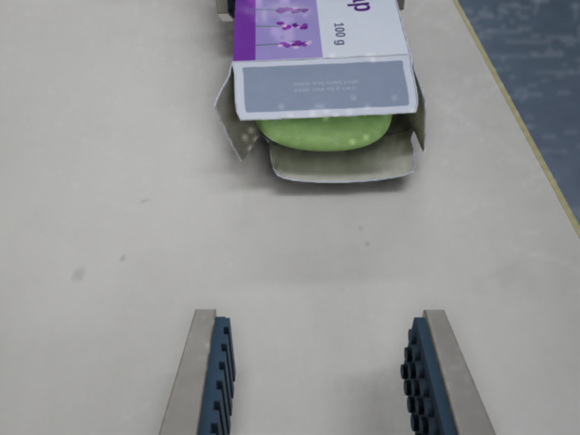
> lateral delta fingertips to the surface at (20,90)
[A] left 4.5in
[B] right 4.5in
A
> how far is the hand from the surface at (452,35) at the finger tips
[A] 3.1in
[B] 31.2in
[C] 6.6in
[D] 14.4in
C
> How long is a straight line from the fingertips to the surface at (141,258)?
[A] 0.3in
[B] 1.4in
[C] 2.9in
[D] 0.7in
C
> how far till the fingertips are even with the surface at (20,90)
[A] 1.8in
[B] 2.9in
[C] 4.8in
C
